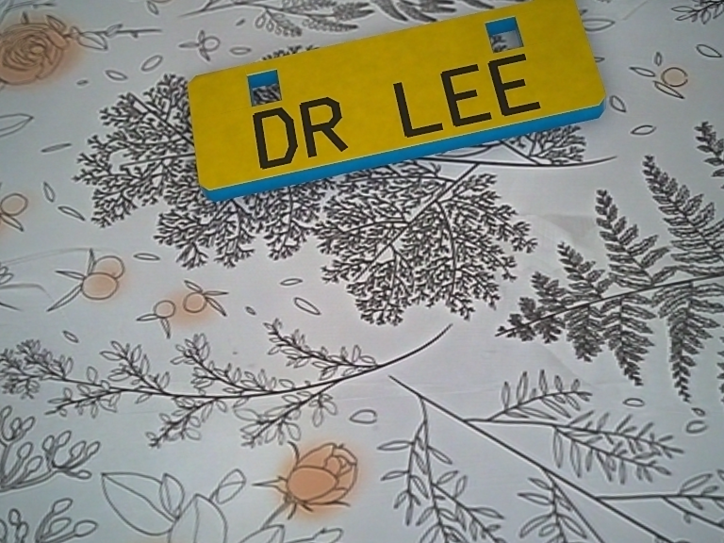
What is the depth value of the lee plate at pixel column 363, row 90? Answer in cm. No need to be exact. Leave out the unit.
40
Could you work out the distance between the spot at pixel column 8, row 44 and the spot at pixel column 157, row 205? Answer in cm. No need to be exact. Leave out the unit.
9
closer one? the spot at pixel column 8, row 44 / the spot at pixel column 101, row 331
spot at pixel column 101, row 331
Between the lee plate at pixel column 363, row 90 and the spot at pixel column 177, row 17, how far is it? Answer in cm. No need to be exact. Leave out the unit.
8
If you stretched a string from the spot at pixel column 109, row 401 straight to the spot at pixel column 101, row 331, how long would it be? Answer in cm. No need to be exact. Leave out the unit.
2
distance camera the spot at pixel column 217, row 336
Answer in cm. No need to be exact. Leave out the unit.
37
